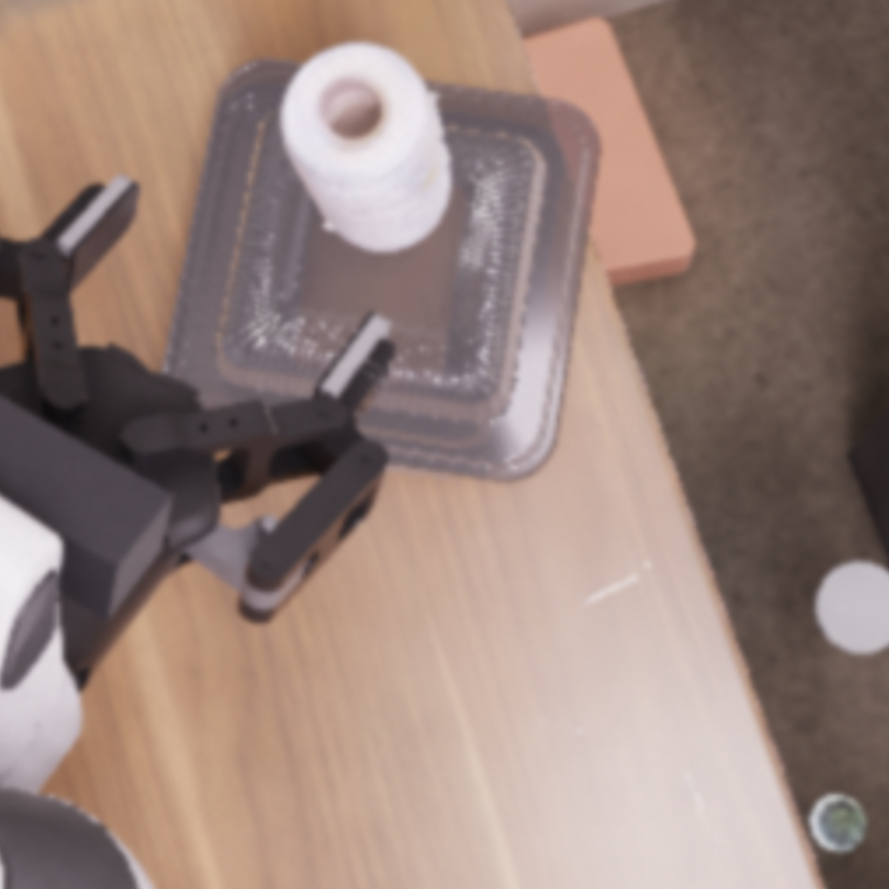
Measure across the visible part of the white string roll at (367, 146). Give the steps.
Actual size ≈ 5.0 cm
Endpoints: (301, 180), (436, 113)
Apparent size = √((436 − 301)² + (180 − 113)²) = 151 px
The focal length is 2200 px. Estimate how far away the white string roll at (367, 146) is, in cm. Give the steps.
Depth = focal length × actual size ÷ apparent size = 2200 × 5.0 ÷ 151 = 72.8 cm
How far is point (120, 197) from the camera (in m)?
0.690
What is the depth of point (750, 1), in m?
1.839
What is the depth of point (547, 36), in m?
1.775
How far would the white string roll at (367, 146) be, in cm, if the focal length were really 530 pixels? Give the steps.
Depth = focal length × actual size ÷ apparent size = 530 × 5.0 ÷ 151 = 17.5 cm
